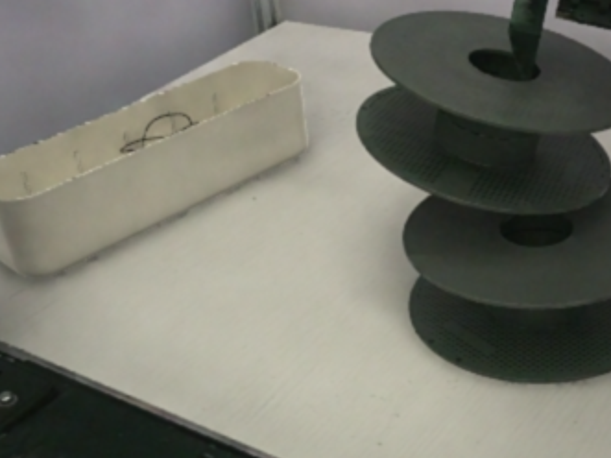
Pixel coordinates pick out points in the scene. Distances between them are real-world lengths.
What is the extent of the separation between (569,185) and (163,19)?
2.543ft

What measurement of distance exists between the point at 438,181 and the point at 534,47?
11.5cm

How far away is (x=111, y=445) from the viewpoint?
2.318 feet

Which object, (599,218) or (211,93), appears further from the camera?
(211,93)

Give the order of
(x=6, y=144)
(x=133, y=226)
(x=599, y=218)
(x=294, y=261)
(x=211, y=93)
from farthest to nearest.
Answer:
1. (x=6, y=144)
2. (x=211, y=93)
3. (x=133, y=226)
4. (x=294, y=261)
5. (x=599, y=218)

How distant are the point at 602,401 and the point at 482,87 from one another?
0.753ft

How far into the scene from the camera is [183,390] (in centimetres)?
74.4

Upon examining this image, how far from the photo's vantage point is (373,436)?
0.67 m

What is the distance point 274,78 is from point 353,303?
0.35 meters

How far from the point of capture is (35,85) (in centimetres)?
121.7

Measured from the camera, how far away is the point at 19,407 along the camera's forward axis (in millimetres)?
741

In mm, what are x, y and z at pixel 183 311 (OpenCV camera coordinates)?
(-99, 67, 833)

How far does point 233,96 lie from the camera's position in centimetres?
109.6

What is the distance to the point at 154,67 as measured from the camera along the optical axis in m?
1.36

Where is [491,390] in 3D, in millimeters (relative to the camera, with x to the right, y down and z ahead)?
(130, 112, 697)

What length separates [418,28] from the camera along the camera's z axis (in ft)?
2.52

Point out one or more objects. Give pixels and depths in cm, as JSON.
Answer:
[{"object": "cream white tray", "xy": [244, 111], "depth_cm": 98.4}, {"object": "dark grey spool", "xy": [488, 139], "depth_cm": 72.4}]

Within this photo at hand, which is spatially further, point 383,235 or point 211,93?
point 211,93
